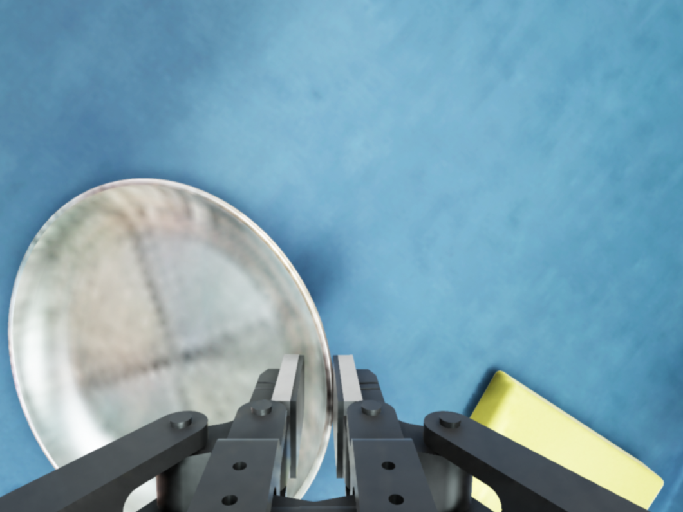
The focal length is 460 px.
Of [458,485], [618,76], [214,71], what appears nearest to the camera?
[458,485]

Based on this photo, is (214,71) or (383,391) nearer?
(214,71)

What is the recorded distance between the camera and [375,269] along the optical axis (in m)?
0.206

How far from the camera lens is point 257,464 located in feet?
0.268

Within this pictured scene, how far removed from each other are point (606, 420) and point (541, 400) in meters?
0.053

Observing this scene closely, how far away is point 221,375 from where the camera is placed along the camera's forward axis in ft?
0.569

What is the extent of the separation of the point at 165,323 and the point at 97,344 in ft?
0.119

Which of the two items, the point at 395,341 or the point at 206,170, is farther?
the point at 395,341

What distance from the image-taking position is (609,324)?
8.91 inches

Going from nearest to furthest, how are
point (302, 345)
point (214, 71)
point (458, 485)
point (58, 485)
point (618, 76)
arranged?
point (58, 485)
point (458, 485)
point (302, 345)
point (214, 71)
point (618, 76)

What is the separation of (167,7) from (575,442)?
25.9cm

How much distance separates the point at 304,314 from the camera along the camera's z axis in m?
0.155

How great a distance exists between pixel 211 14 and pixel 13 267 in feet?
0.429

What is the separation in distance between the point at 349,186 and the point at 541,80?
0.315 feet

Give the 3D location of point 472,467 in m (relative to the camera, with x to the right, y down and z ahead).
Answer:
(0.027, 0.044, 0.095)

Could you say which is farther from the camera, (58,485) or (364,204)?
(364,204)

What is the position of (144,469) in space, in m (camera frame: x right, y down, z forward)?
(-0.039, 0.042, 0.090)

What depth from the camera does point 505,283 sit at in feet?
0.707

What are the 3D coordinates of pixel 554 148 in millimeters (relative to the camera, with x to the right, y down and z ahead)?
(96, -48, 206)

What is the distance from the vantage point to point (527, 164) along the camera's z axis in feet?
0.676

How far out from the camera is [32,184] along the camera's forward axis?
18.2 centimetres

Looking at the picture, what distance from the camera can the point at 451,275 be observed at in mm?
211
